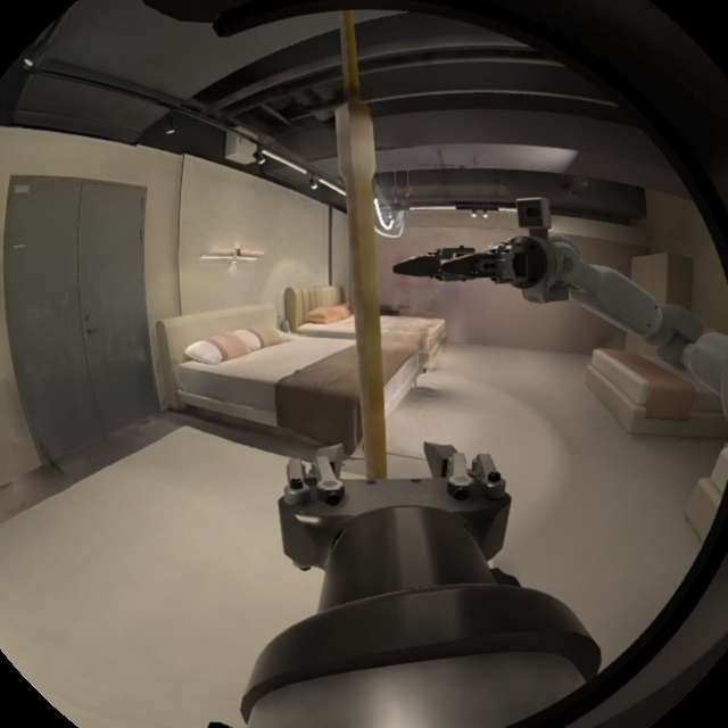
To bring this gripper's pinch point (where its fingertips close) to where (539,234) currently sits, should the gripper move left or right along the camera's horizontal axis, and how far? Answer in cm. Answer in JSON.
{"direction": "right", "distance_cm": 22.9}

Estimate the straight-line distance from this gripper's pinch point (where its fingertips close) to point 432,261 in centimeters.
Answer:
19.4

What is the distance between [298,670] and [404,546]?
4.2 centimetres

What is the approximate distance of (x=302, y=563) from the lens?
0.337 feet

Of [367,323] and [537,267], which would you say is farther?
[537,267]

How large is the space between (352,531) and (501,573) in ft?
0.139

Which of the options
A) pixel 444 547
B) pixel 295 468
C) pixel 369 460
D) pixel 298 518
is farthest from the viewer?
pixel 369 460

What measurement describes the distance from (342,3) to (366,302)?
0.218m

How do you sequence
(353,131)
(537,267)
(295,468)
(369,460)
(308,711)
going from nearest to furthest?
(308,711) < (295,468) < (353,131) < (369,460) < (537,267)

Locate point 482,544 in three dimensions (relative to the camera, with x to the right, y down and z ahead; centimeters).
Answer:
(4.2, 6.4, 9.6)

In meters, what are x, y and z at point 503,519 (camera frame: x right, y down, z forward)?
(0.054, 0.060, 0.105)

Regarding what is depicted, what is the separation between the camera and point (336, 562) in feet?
0.237

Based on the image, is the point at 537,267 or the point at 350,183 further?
the point at 537,267

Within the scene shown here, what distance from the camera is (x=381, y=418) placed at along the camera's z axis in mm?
254

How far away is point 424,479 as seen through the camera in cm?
13.6

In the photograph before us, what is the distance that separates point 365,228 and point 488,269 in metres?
0.116

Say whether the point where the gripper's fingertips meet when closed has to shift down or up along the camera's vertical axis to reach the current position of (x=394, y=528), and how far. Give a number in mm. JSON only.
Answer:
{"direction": "up", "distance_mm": 18}

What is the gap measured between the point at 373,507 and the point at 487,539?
0.145 ft

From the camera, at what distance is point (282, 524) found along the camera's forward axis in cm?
10.9

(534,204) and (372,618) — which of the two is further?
(534,204)

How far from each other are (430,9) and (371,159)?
0.226 m

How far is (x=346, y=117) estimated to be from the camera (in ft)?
0.593

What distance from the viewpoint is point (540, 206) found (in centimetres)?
33.2

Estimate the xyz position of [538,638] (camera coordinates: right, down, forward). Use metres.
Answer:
(0.024, 0.038, 0.027)

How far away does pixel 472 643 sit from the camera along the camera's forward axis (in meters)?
0.027

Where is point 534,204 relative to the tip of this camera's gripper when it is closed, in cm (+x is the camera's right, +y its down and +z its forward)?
(20.7, -26.9, 10.9)

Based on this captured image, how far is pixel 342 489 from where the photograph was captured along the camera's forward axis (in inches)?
4.58
